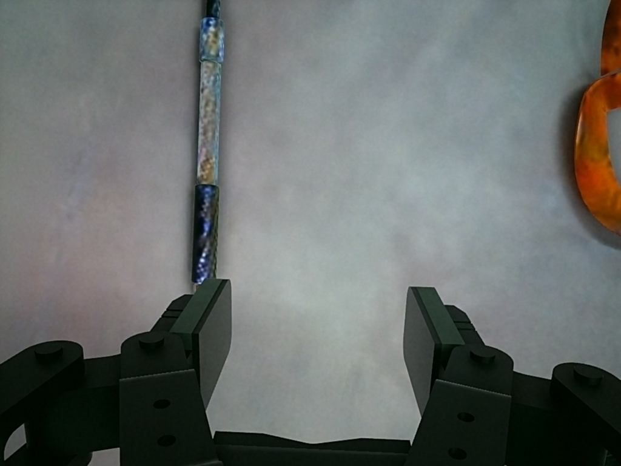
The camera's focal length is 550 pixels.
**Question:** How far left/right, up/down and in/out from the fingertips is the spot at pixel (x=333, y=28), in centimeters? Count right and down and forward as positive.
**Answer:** [0.4, -8.6, 11.7]

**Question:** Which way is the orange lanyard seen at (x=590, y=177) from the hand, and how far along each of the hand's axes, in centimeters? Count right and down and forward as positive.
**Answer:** [11.3, -2.4, 9.3]

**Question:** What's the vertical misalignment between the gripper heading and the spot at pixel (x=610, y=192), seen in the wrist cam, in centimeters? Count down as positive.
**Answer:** -1.9

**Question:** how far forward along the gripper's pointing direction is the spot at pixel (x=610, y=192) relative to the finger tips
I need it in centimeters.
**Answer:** 9.0

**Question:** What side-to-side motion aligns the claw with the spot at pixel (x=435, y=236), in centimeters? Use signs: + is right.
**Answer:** 4.9

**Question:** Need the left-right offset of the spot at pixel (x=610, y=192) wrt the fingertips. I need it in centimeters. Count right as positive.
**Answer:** 12.1

